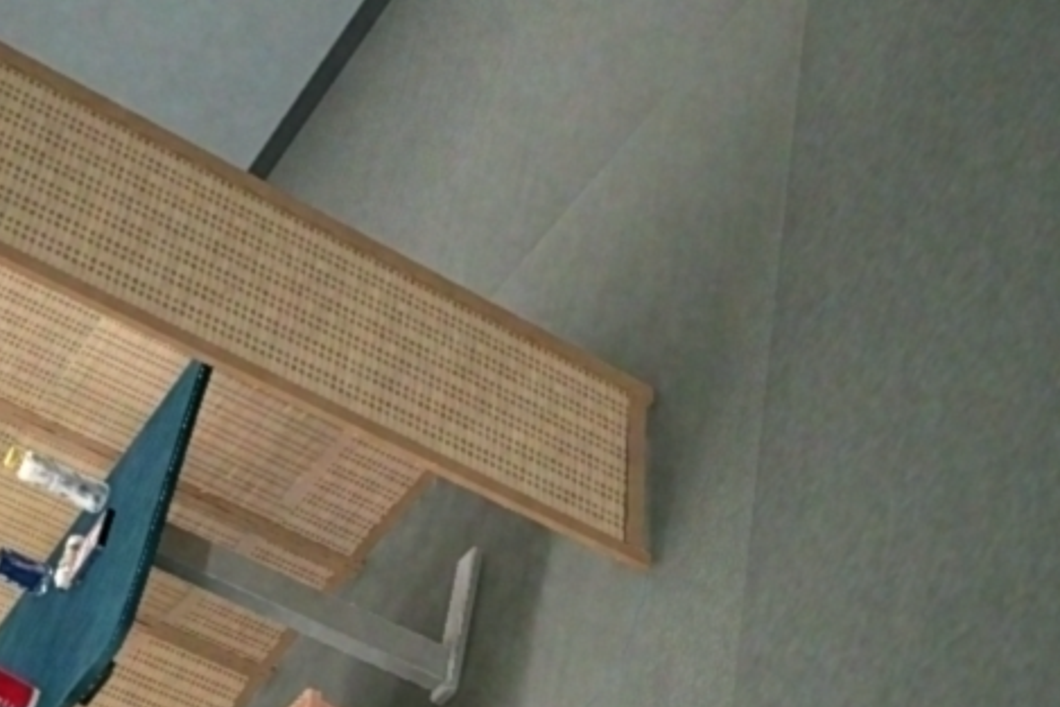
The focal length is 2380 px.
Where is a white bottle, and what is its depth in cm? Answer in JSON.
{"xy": [89, 500], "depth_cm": 480.8}
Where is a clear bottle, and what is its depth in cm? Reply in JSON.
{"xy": [41, 574], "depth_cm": 501.3}
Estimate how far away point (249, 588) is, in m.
4.542
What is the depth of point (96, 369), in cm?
524.8
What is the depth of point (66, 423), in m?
5.400
